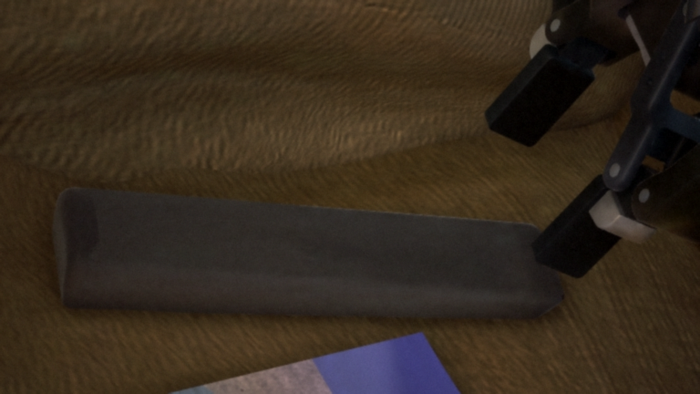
**Give me the depth of pixel (659, 248). Measure in cm. Format: JSON**
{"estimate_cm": 90.1}

**From the camera's point of view, is pixel (151, 220) more than 200 cm away? Format: JSON**
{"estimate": false}

**dist pixel (454, 241) to pixel (476, 169)? Measure in cm. Format: JSON**
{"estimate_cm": 7.3}

**Quick check: how far is pixel (424, 109) from pixel (659, 248)? Measure in cm. Format: JSON**
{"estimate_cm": 10.8}

**Measure pixel (458, 188) to pixel (151, 220), straight line. Measure in cm. Format: JSON**
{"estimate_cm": 14.4}

